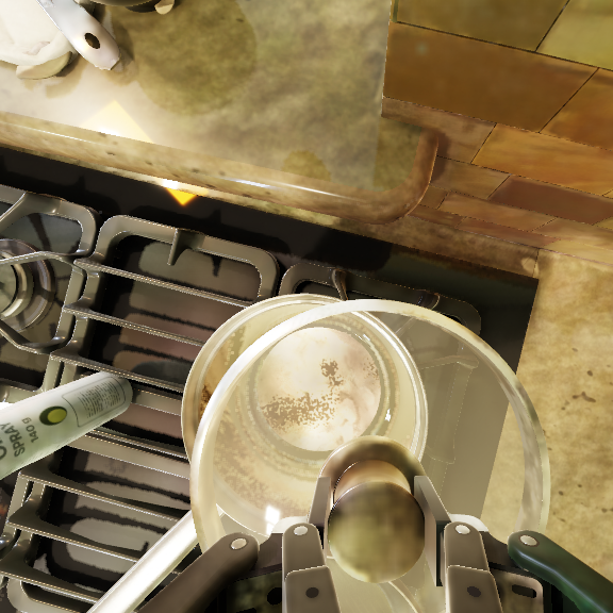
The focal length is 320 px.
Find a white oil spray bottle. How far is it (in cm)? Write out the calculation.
Pixel: (23, 436)
Opposite edges: (12, 404), (42, 457)
Size in pixels = √((42 − 12)² + (457 − 404)²) = 61 px
Physical size ≈ 5.0 cm
Depth = focal length × physical size / size in pixels = 320 × 5.0 / 61 = 26.2 cm
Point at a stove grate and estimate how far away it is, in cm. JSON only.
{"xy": [88, 302], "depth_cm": 35.5}
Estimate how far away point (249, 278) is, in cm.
38.1
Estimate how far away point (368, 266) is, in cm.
37.8
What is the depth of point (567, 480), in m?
0.371
